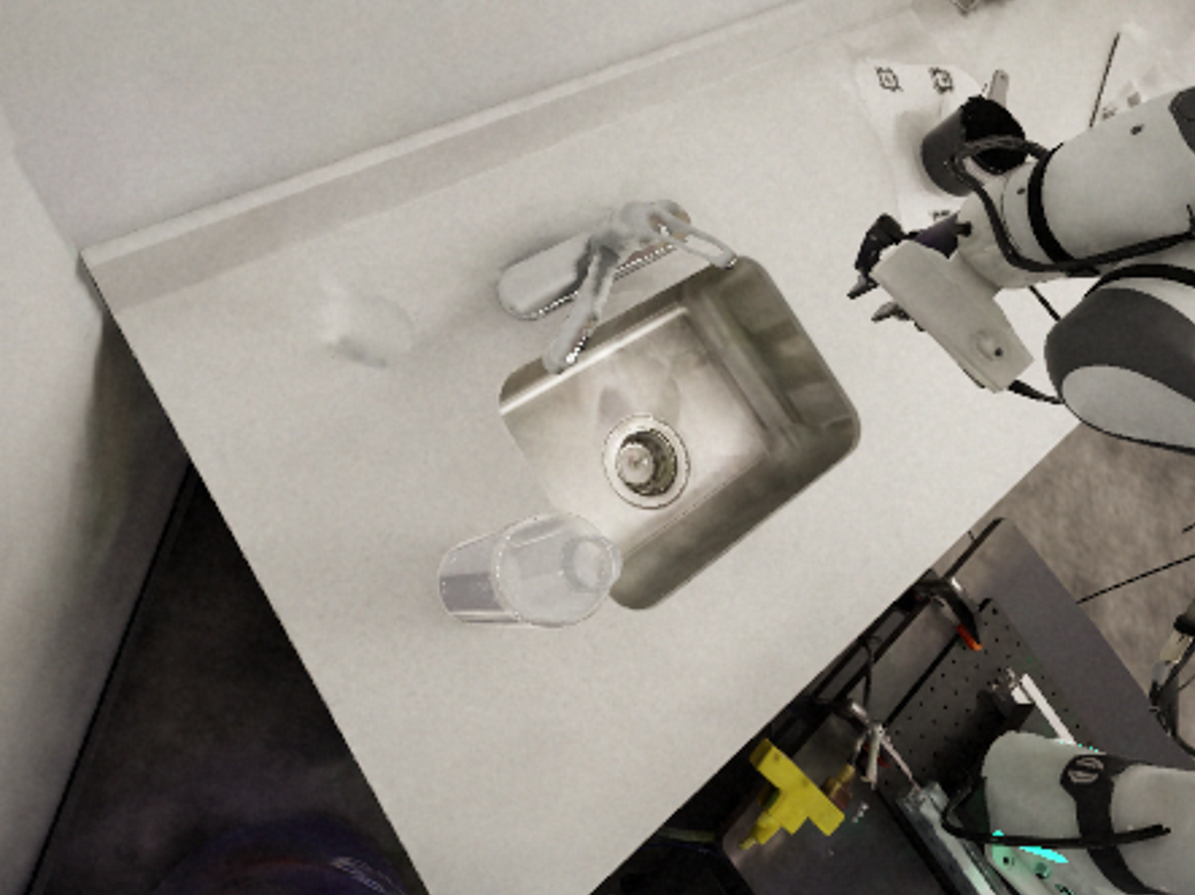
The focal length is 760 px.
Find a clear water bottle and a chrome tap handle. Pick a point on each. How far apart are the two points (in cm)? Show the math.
Clear water bottle: pixel (497, 564), depth ≈ 47.9 cm
Chrome tap handle: pixel (632, 222), depth ≈ 72.5 cm
Gap across the image ≈ 28.5 cm
Depth gap = 72.5 - 47.9 = 24.6 cm
Total distance = sqrt(gap across the image^2 + depth gap^2) = sqrt(28.5^2 + 24.6^2) = 37.6 cm
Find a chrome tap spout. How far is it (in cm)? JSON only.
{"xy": [559, 346], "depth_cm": 60.6}
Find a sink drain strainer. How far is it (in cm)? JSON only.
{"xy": [637, 470], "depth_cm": 96.3}
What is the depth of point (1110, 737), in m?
1.041
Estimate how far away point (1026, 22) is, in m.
1.229
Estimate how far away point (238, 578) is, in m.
1.391
